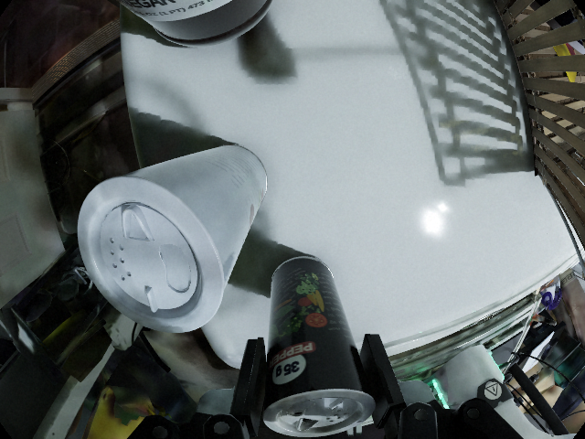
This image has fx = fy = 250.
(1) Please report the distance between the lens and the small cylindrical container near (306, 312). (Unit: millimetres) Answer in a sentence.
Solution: The depth is 98 mm.
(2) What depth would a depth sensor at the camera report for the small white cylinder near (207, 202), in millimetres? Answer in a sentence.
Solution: Its depth is about 50 mm.
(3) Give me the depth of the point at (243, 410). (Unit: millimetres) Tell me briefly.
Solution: 58 mm from the camera.
